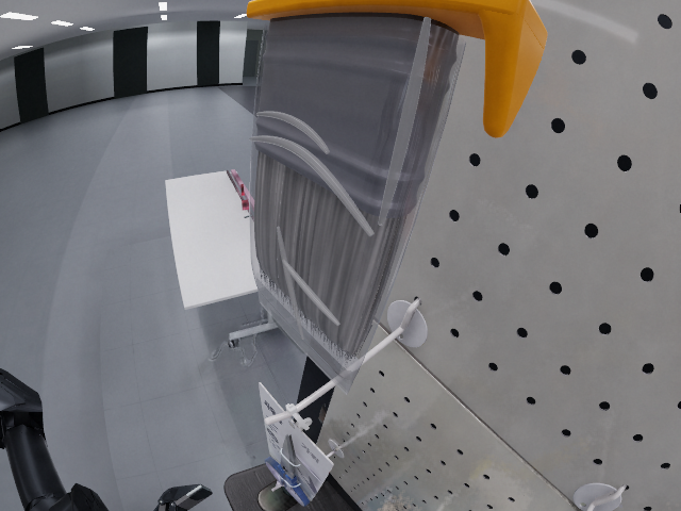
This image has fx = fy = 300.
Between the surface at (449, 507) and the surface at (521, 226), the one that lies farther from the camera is the surface at (449, 507).
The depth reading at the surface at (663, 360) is 6.3 cm.
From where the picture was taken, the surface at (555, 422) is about 10.9 cm away.
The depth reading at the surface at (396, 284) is 18.1 cm.
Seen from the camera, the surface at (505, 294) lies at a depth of 12.3 cm.
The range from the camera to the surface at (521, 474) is 13.0 cm.
